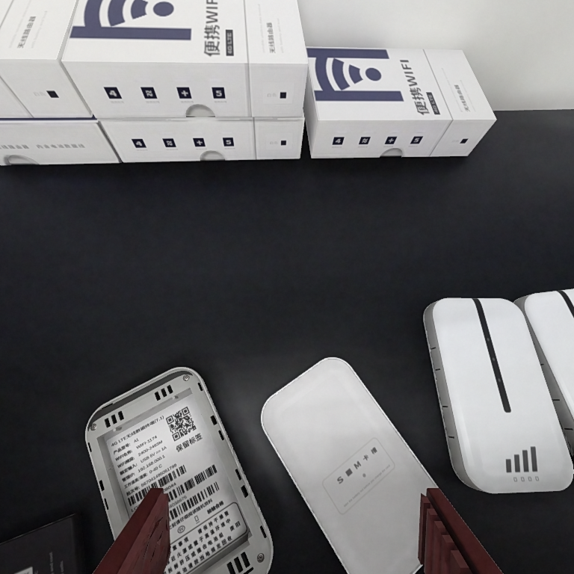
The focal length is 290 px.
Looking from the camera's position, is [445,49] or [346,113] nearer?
[346,113]

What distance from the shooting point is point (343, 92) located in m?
0.22

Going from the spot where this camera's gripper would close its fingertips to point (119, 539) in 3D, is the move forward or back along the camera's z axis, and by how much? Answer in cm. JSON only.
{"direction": "back", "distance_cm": 1.7}

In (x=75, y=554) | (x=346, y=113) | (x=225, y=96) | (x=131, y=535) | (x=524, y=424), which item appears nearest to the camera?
(x=131, y=535)

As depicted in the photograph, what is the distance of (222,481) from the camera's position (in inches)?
5.77

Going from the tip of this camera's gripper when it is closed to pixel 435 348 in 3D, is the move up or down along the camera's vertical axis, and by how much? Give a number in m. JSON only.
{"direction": "up", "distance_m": 0.035}

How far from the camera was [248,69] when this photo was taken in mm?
173

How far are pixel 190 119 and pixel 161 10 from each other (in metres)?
0.06

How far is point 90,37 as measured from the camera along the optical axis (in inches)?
6.63

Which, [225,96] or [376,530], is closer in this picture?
[376,530]

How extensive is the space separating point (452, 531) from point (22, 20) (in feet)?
1.02

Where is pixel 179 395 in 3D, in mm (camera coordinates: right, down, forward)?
(-60, 60, 160)

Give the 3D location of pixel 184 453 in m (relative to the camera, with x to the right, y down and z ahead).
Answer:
(-0.053, 0.086, 0.150)

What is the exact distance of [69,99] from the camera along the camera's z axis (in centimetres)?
18.0

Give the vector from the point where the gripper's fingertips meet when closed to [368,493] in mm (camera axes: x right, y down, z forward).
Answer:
(42, 38, 66)

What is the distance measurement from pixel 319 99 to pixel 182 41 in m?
0.10

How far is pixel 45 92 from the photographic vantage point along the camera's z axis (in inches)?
6.88

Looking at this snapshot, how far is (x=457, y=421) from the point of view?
15.9cm

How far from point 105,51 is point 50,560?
0.858 ft

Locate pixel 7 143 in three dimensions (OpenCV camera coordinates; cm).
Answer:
(-19.5, -10.0, 20.1)

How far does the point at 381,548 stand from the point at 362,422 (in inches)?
2.30

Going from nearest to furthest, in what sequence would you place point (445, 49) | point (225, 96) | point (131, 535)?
1. point (131, 535)
2. point (225, 96)
3. point (445, 49)

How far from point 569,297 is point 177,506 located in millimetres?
265

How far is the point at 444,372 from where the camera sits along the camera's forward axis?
0.558 ft

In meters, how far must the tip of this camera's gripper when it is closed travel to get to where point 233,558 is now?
0.07

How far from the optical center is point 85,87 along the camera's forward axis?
0.570 feet

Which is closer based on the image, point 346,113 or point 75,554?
point 75,554
